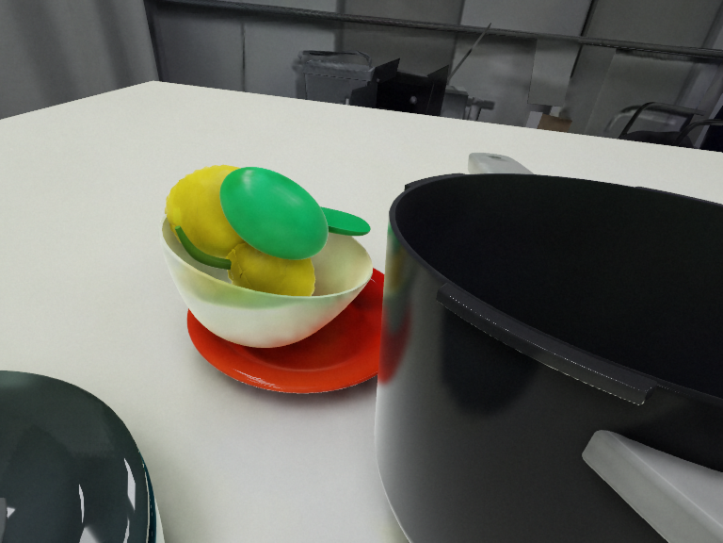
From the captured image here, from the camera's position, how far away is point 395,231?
0.083 meters

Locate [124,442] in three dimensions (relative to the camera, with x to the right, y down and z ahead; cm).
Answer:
(-5.6, 4.0, 9.5)

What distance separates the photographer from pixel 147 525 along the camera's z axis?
0.082 m

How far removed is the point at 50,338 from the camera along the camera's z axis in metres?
0.163

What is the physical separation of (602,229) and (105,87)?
1.410 meters

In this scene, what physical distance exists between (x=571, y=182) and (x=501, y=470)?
0.109 m

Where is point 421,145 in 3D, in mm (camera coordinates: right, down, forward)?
(68, -144, 462)

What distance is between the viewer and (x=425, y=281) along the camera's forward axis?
69 millimetres

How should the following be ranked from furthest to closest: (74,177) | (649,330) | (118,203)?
(74,177)
(118,203)
(649,330)

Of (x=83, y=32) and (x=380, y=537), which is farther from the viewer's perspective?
(x=83, y=32)

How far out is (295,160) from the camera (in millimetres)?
375

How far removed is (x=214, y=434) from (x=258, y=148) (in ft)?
1.041

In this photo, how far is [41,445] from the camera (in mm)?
91

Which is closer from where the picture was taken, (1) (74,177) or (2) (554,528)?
(2) (554,528)

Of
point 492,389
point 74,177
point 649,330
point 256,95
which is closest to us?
point 492,389

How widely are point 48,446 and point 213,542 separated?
0.048 metres

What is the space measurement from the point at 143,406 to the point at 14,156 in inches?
11.68

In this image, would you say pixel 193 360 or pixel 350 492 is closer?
pixel 350 492

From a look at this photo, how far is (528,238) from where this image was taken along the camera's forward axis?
0.149 metres

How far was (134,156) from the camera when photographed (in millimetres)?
344

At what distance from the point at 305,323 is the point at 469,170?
4.62 inches

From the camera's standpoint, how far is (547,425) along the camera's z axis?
5.7cm

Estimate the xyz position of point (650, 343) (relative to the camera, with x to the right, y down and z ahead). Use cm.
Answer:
(10.2, 2.5, 14.3)
